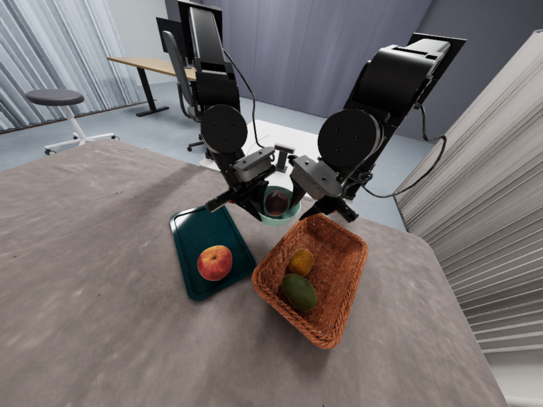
* **less depth (the dark red fruit at pixel [279, 206] vs the point at [262, 295]):** The point at [262, 295]
* **depth to the yellow-brown fruit at pixel [301, 264]:** 39.0 centimetres
* **distance to the point at [532, 232] minus distance to the point at [140, 371]:** 57.3 centimetres
* **the point at [190, 196] depth from viewpoint:** 56.4 centimetres
* **the green fruit at pixel [297, 288] or the point at [109, 149] farther away:** The point at [109, 149]
* **measured depth of the point at [473, 200]:** 113.8 centimetres
* **depth reading for the point at [343, 185]:** 66.1 centimetres
